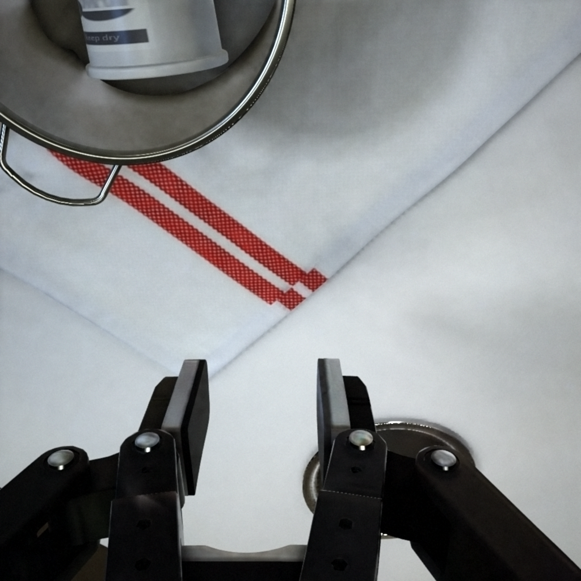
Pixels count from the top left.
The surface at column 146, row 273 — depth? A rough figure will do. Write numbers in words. twenty-seven centimetres
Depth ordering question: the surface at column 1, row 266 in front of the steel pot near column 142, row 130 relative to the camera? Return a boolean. false
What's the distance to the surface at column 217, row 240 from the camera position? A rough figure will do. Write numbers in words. twenty-six centimetres
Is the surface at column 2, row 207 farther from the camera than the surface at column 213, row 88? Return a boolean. true
